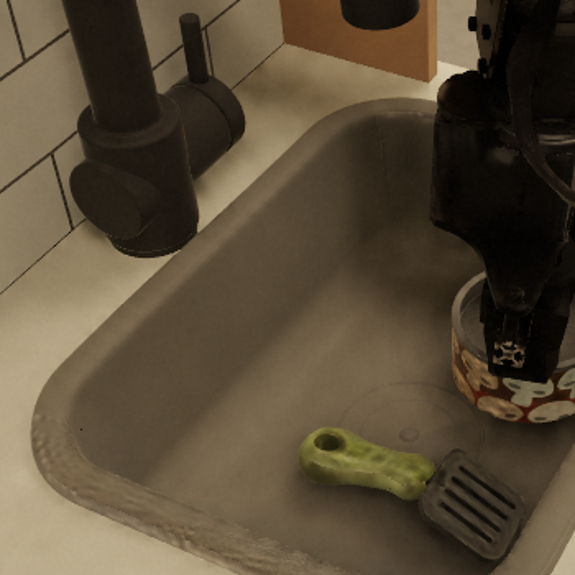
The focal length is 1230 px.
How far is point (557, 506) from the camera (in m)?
0.38
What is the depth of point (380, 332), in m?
0.53
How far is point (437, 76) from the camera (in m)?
0.55
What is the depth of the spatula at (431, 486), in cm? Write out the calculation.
Physical size ≈ 8.5 cm
Opposite edges: (315, 431), (517, 527)
Size in the image = √((517 − 315)² + (527 − 431)²) = 224 px
Depth = focal length × physical size ÷ size in the image = 1230 × 8.5 ÷ 224 = 46.7 cm
